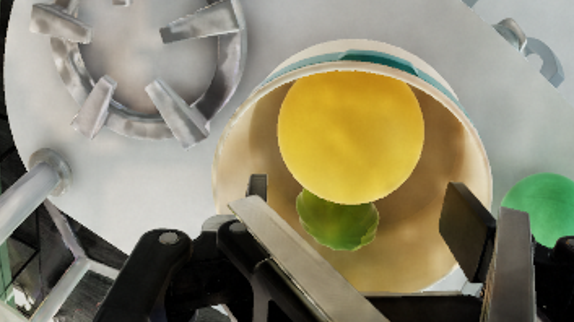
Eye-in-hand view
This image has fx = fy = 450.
1. Give the sideways, vertical and forward/back distances from the fingertips to the point at 327,75. Reply in plain English.
For the jaws to reach the point at 327,75, they need to travel 1.0 centimeters left, 4.0 centimeters up and 2.3 centimeters forward.
2. How far is the point at 353,239 from the end of the gripper fingers? Reply in plain English.
Distance from the fingertips to the point at 353,239: 5.6 centimeters.
